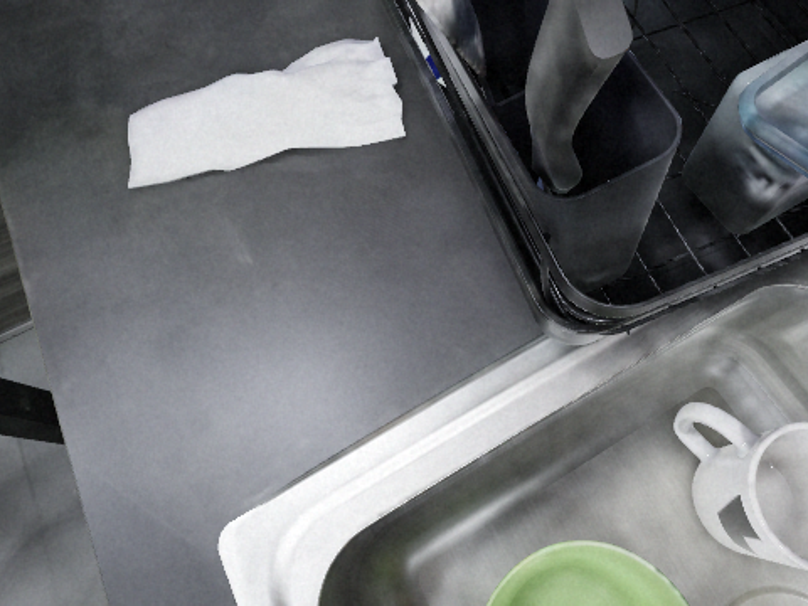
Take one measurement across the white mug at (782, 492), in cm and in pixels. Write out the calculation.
Actual size: about 8.8 cm
Opposite edges: (771, 560), (795, 422)
Apparent size = sqrt((795 - 771)^2 + (560 - 422)^2) = 140 px
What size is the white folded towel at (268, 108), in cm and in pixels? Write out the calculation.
Actual size: about 20.1 cm
Opposite edges: (128, 135), (396, 84)
Apparent size = sqrt((396 - 128)^2 + (135 - 84)^2) = 273 px
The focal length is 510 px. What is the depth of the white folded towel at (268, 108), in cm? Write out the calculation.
Distance = focal length * actual size / apparent size = 510 * 20.1 / 273 = 37.5 cm
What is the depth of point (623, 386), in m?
0.417
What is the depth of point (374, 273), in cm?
33.8
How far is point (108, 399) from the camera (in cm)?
30.8
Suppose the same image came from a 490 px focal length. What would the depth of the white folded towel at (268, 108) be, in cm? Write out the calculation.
Distance = focal length * actual size / apparent size = 490 * 20.1 / 273 = 36.1 cm
